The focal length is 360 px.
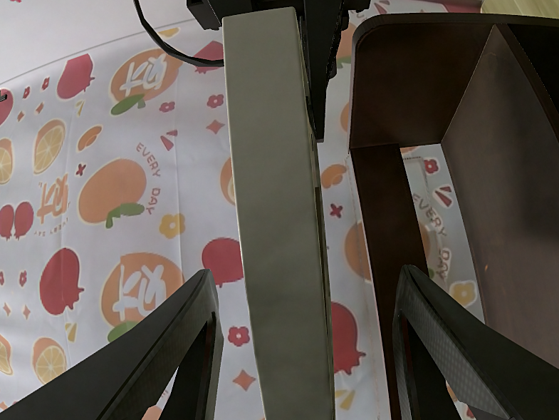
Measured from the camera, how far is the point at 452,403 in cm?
7.4

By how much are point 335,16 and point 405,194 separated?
27.1 centimetres

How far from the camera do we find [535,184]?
0.725 ft

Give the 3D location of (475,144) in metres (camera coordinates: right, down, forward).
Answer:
(0.196, -0.065, 0.316)

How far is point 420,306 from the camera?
0.242 feet

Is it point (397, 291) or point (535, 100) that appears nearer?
point (397, 291)

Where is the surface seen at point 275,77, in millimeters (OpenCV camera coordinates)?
(-1, -33, 84)

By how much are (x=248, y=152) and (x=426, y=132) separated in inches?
14.05

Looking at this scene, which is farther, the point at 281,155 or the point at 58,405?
the point at 281,155

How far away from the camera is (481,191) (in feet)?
1.040

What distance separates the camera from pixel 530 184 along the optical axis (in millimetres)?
228

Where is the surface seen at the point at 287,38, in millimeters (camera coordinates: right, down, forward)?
(2, -43, 82)

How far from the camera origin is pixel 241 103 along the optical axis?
0.279ft

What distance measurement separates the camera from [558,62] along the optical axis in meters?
0.263

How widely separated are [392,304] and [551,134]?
22.2 centimetres

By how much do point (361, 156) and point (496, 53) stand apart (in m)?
0.198

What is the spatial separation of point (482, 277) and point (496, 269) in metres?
0.037

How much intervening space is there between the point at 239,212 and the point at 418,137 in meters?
0.365

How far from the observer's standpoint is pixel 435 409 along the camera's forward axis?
0.074 meters

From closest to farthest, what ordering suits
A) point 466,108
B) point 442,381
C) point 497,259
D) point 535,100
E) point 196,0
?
point 442,381, point 196,0, point 535,100, point 497,259, point 466,108

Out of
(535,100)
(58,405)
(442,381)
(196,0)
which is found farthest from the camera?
(535,100)

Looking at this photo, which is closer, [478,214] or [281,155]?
[281,155]

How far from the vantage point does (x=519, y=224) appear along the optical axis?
0.251 meters
